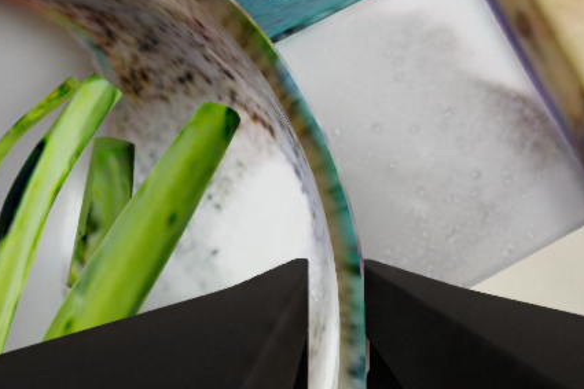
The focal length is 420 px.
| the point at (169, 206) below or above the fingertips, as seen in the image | Above. |
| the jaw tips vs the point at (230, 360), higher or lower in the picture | Higher. |
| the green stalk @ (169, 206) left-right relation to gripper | Left. |
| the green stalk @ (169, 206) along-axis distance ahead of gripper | 1 inch. |
